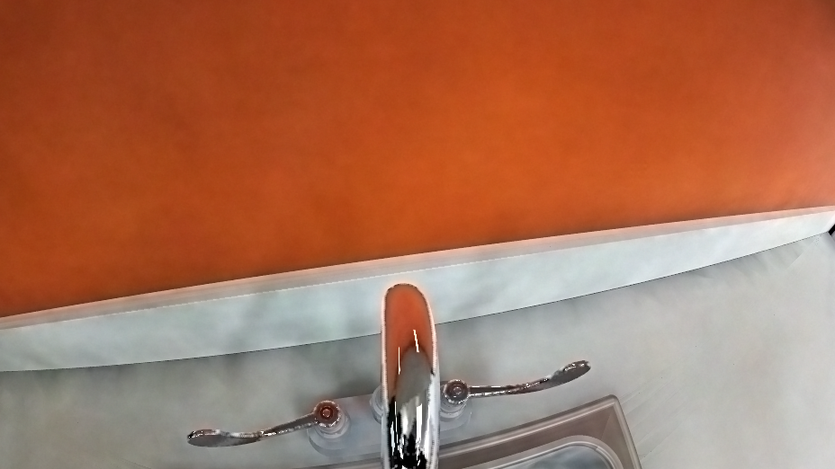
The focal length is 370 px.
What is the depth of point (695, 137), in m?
0.237
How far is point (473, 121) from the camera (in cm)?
21.2
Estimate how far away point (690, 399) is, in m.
0.320
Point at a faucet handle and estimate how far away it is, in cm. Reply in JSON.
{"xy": [453, 395], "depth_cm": 27.6}
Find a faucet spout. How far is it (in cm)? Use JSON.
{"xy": [399, 416], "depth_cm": 10.1}
